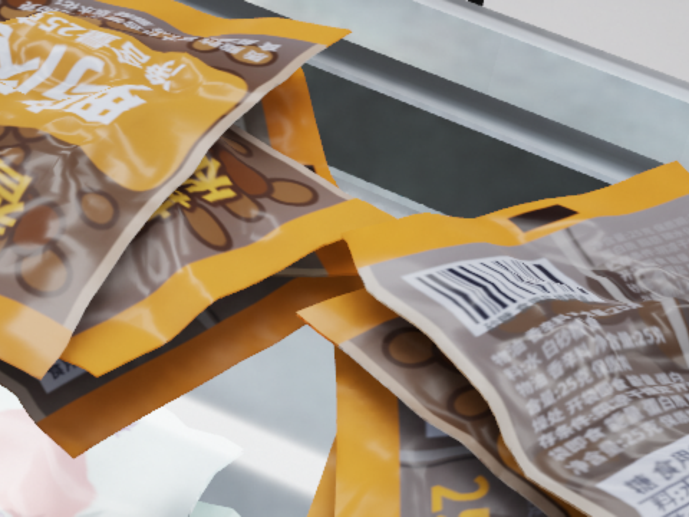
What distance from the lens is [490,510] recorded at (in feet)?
0.91

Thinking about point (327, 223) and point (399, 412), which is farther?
point (327, 223)

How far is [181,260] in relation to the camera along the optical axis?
0.31 m

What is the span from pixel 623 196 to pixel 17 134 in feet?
0.36

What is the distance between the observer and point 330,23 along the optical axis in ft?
1.49

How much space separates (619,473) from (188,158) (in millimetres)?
101

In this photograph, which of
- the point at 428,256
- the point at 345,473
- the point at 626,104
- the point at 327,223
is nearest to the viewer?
the point at 345,473

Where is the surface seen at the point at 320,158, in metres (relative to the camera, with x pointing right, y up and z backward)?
(-0.005, 0.020, -0.358)

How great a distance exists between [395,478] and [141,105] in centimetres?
8.7

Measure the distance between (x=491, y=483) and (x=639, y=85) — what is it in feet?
0.54

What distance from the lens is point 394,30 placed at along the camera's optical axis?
446mm

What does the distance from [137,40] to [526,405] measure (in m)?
0.12

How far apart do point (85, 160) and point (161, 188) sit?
0.01 meters

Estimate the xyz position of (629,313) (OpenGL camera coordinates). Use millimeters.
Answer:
(46, -9, -287)

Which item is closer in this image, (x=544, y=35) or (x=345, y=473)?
(x=345, y=473)

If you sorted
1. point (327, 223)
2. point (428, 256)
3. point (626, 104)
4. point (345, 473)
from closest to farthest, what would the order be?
1. point (345, 473)
2. point (428, 256)
3. point (327, 223)
4. point (626, 104)

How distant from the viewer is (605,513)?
258 millimetres

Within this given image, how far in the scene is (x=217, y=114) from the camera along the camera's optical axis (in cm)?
33.0

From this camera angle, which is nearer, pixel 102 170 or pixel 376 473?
pixel 376 473

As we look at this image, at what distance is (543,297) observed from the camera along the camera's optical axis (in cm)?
29.0

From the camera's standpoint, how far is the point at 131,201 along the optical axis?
308 millimetres

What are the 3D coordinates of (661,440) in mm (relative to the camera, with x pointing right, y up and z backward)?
(47, -27, -267)

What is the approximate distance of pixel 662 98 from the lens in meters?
0.42
